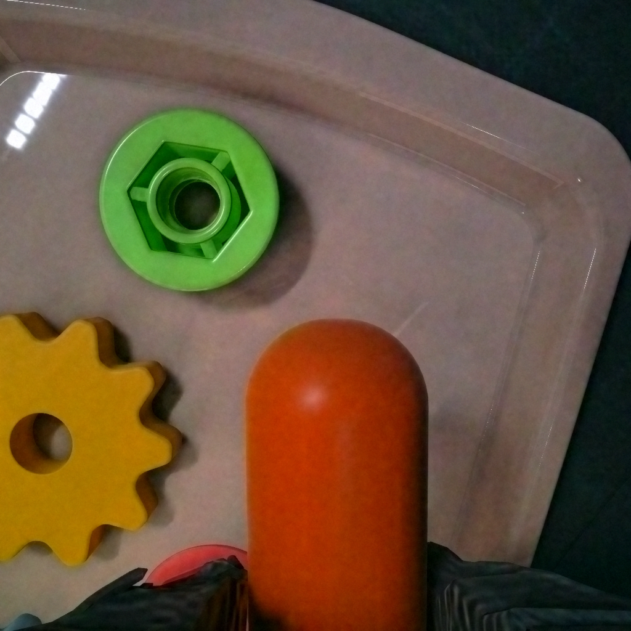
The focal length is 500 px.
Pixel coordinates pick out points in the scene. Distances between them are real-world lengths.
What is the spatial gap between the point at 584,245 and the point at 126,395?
0.319ft

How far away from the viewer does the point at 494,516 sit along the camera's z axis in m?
0.106

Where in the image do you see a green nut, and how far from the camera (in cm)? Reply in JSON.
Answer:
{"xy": [219, 143], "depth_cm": 9.4}

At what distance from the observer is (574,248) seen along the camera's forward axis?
0.101 m

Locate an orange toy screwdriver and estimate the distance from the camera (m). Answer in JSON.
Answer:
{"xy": [321, 534], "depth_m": 0.046}

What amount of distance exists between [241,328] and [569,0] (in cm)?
9.9

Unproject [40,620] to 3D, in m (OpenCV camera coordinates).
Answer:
(-0.062, 0.069, 0.113)

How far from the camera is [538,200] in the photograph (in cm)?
10.4

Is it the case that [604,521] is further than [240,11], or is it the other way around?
[604,521]

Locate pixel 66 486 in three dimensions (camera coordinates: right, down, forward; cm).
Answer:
(-5.1, 3.5, 10.3)

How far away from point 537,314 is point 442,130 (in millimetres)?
43

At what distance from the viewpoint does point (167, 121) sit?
0.306ft

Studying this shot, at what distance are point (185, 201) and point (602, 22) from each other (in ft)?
0.319

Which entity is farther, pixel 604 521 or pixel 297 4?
pixel 604 521

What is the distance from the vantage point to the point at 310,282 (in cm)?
10.8

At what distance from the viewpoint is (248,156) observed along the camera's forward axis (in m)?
0.094

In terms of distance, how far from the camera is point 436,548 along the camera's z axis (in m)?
0.060

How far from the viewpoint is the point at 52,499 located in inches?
4.05
